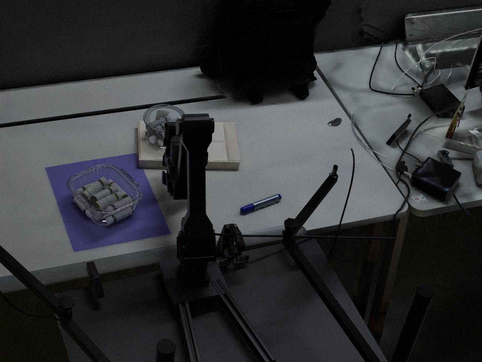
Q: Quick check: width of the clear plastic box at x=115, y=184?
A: 0.16 m
